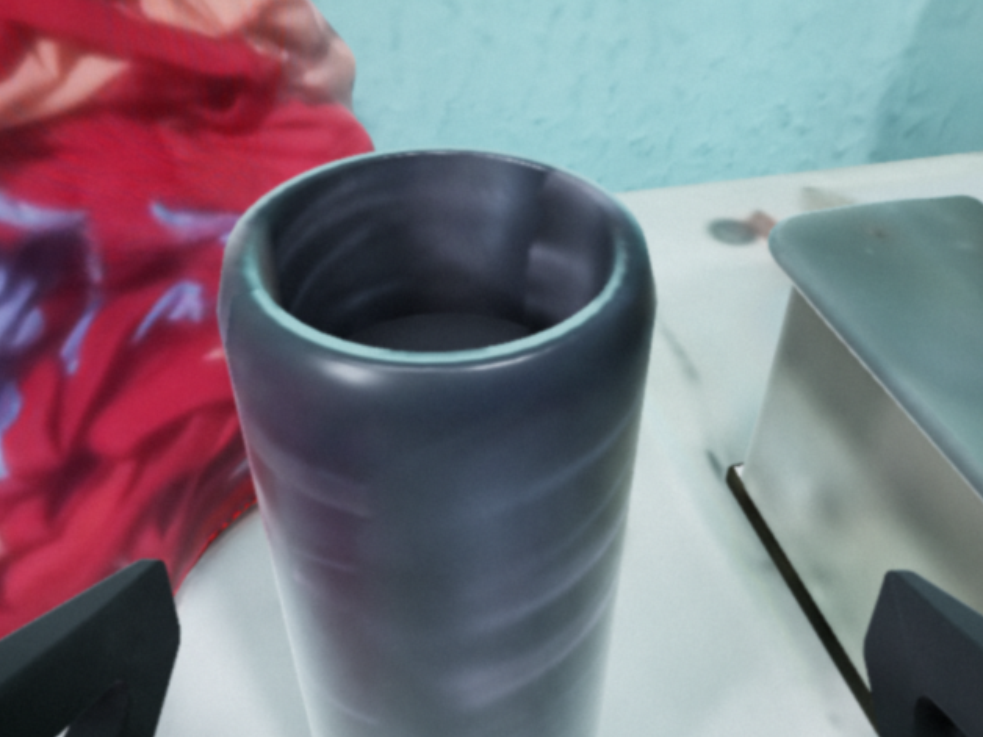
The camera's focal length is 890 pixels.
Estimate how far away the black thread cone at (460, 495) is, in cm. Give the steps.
Real size ≈ 5.4 cm
Edges: (257, 495), (630, 495)
Size in pixels = 630 - 257 = 373 px
Distance = focal length * real size / size in pixels = 890 * 5.4 / 373 = 12.9 cm
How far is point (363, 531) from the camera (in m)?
0.115
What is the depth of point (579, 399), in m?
0.107
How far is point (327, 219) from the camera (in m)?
0.137
